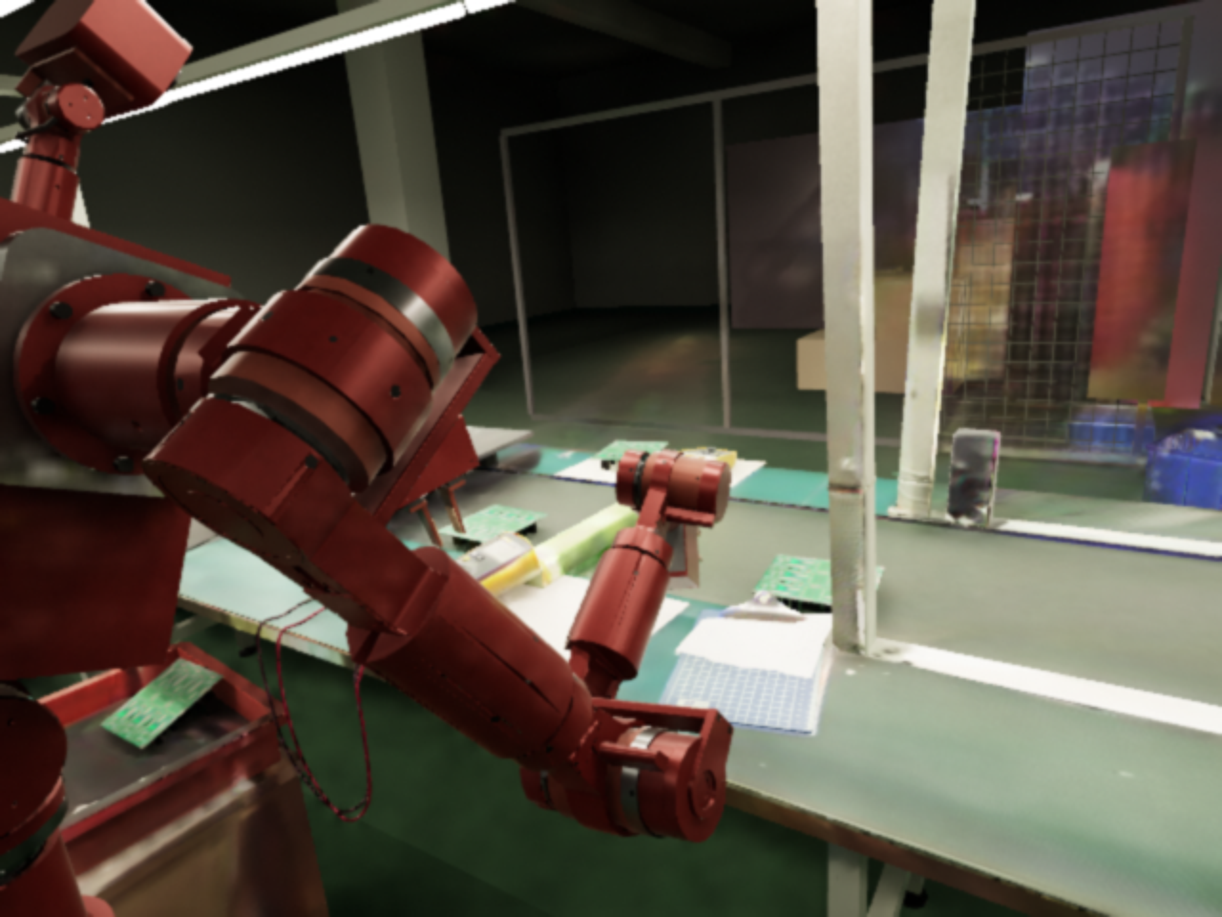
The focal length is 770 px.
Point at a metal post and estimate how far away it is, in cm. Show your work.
Position in the image: (854, 360)
Edge pixels: (825, 328), (874, 326)
Size in pixels = √((874 - 825)² + (328 - 326)²) = 49 px
True size ≈ 5.4 cm
Distance from the camera = focal length · true size / size in pixels = 770 · 5.4 / 49 = 84.9 cm
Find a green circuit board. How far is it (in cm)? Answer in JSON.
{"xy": [142, 713], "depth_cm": 122.4}
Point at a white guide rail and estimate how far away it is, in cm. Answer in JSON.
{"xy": [1026, 677], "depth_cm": 81.5}
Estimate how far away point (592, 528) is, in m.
1.227
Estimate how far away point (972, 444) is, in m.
1.181
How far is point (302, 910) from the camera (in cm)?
124.0
